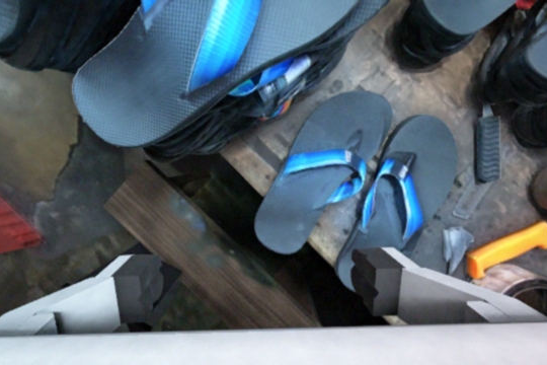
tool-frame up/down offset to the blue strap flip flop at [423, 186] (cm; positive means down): +1.5
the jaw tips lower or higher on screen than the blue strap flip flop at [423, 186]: lower
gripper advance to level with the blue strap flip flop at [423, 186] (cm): 23.8
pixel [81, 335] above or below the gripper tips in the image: below
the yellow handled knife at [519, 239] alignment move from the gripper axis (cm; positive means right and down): +38.3, +8.8
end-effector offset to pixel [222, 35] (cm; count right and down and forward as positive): -1.9, -11.3, +6.4
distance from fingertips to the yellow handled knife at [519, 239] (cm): 44.7
